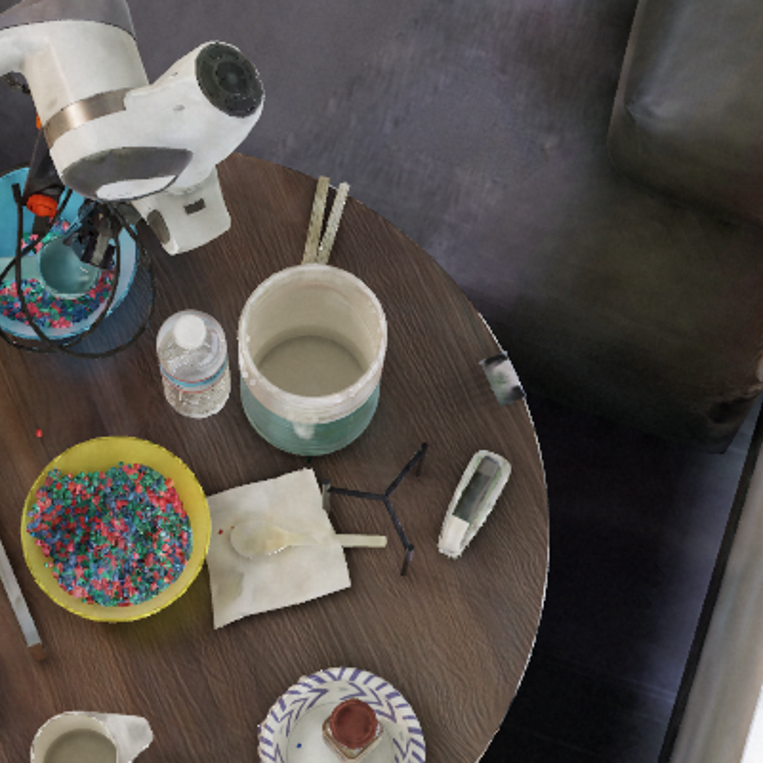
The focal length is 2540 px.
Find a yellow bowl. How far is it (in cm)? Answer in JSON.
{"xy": [77, 458], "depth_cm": 237.7}
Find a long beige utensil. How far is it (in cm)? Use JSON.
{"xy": [319, 203], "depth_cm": 249.5}
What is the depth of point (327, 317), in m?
2.407
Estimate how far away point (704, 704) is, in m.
3.055
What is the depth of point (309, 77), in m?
3.241
